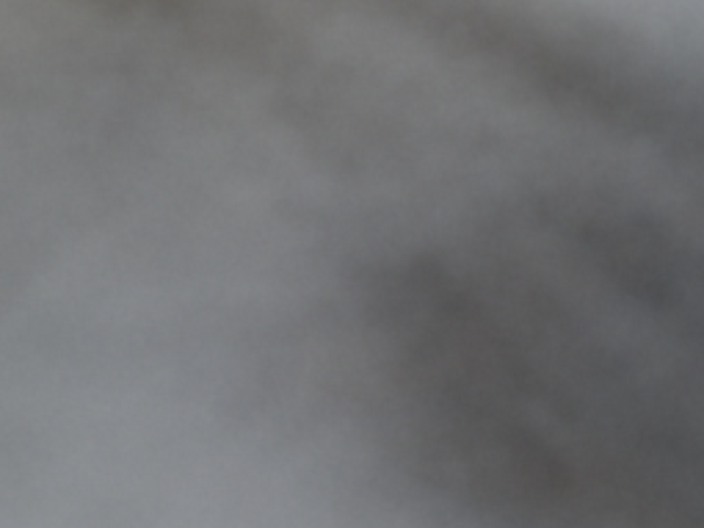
does the spot at pixel (688, 34) sit further than 6 inches away from the lens Yes
Please report the distance between the lens and the spot at pixel (147, 239). (in inches) Approx. 13.0 inches
Looking at this photo, what's the depth of the spot at pixel (81, 100), in inches? Approx. 13.7 inches
If I'm looking through this camera, how far away is the spot at pixel (169, 111), in inches? Approx. 13.7 inches
